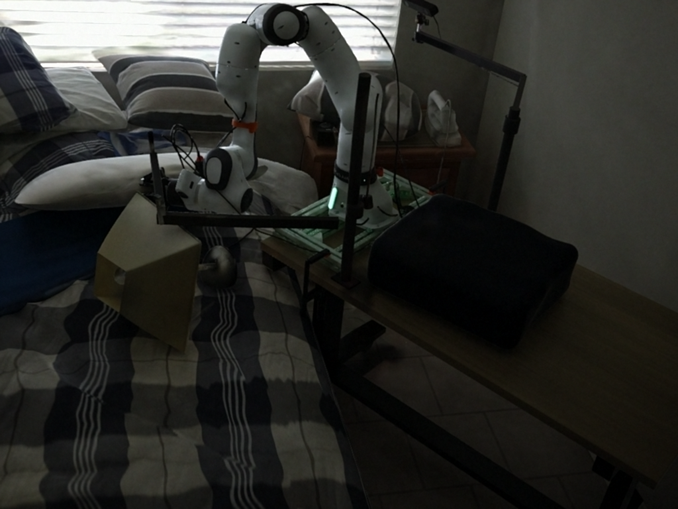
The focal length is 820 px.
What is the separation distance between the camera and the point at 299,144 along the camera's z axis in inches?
140.56

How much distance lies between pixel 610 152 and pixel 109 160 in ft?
5.14

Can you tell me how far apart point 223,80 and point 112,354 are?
2.446 feet

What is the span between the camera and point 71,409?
1.84 metres

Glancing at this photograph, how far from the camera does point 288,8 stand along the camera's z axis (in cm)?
204.1

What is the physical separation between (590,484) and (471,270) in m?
1.08

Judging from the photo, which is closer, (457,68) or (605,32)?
(605,32)

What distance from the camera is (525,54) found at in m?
3.19

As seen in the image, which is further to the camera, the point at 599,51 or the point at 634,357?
the point at 599,51

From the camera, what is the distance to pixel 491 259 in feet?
6.86

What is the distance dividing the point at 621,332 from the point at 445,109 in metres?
1.37

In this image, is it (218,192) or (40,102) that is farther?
(40,102)

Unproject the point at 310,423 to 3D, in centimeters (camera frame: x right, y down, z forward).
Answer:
(-6.8, 39.9, 193.2)

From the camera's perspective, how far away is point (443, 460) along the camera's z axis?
8.924ft

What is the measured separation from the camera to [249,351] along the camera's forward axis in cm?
208.3

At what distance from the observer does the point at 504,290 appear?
2.00 meters

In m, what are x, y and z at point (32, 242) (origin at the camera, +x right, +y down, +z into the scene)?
(-0.865, -0.033, 2.305)
